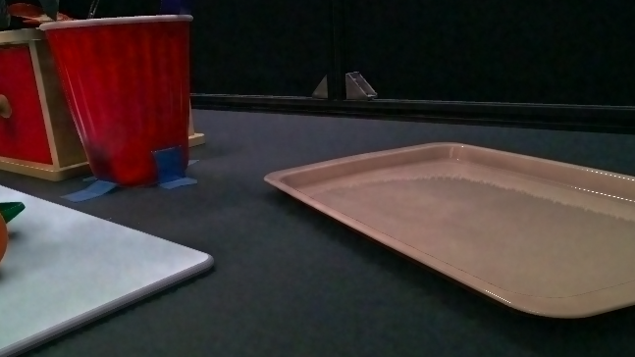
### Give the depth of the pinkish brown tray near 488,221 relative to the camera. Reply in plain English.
It's 26.2 cm away.

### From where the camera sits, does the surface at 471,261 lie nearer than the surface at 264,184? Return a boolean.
True

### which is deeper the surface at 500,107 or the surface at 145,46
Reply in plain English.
Looks like the surface at 500,107.

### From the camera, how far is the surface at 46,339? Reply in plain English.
17.8 cm or so.

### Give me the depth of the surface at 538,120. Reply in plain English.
That's 48.5 cm.

